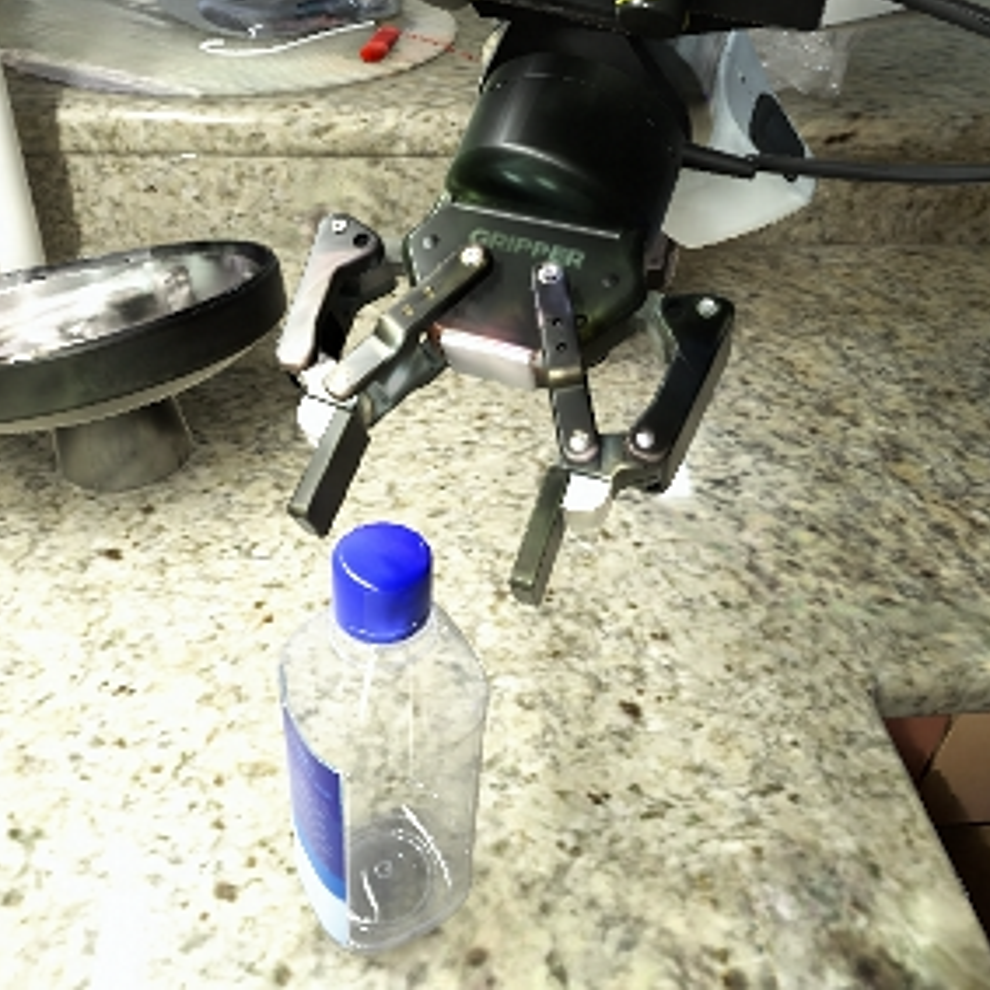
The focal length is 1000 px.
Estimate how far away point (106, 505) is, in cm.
57.4
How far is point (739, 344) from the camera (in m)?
0.75
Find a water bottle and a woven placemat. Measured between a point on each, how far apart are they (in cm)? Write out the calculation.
Water bottle: pixel (376, 732), depth ≈ 30.0 cm
Woven placemat: pixel (117, 12), depth ≈ 94.0 cm
Offset across the image ≈ 57.1 cm
Depth offset = 94.0 − 30.0 = 64.0 cm
Distance = √(offset across the image² + depth offset²) = √(57.1² + 64.0²) = 85.8 cm
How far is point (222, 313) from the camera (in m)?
0.52
